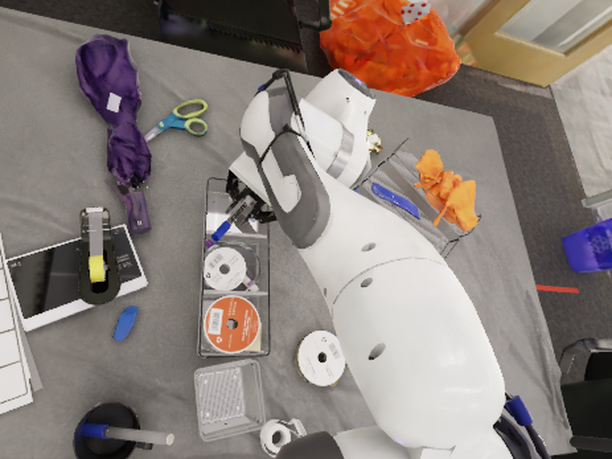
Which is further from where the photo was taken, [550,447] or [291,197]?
[550,447]

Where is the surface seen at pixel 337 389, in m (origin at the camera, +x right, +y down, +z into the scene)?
(0.060, 0.313, 0.784)

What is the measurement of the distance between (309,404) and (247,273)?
0.272 meters

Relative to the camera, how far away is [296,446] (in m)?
0.279

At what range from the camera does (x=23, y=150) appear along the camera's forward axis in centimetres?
67.2

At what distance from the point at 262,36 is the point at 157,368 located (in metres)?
1.126

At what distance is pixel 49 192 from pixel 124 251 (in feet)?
0.576

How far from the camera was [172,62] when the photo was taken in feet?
2.789

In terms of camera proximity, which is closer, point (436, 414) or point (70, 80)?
point (436, 414)

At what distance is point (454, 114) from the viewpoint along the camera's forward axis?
1.181 meters

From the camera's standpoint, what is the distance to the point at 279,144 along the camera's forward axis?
407 millimetres

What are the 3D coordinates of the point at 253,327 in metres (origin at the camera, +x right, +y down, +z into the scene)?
(-0.095, 0.173, 0.692)

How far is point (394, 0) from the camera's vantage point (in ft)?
6.256

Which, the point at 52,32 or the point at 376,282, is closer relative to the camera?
the point at 376,282

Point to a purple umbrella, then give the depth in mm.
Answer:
[101, 69], 697 mm

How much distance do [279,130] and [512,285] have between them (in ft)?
2.912

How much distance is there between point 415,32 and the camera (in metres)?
1.899

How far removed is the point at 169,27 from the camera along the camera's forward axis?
1186 millimetres
